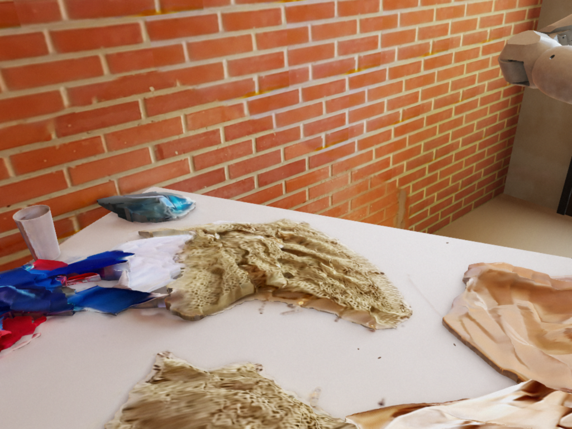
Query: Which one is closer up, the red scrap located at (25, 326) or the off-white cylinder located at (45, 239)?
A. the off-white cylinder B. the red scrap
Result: B
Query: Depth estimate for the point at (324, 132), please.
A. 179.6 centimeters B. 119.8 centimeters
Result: A
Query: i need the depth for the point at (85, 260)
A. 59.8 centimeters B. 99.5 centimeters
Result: B
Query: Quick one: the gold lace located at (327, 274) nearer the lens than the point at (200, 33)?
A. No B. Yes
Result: B
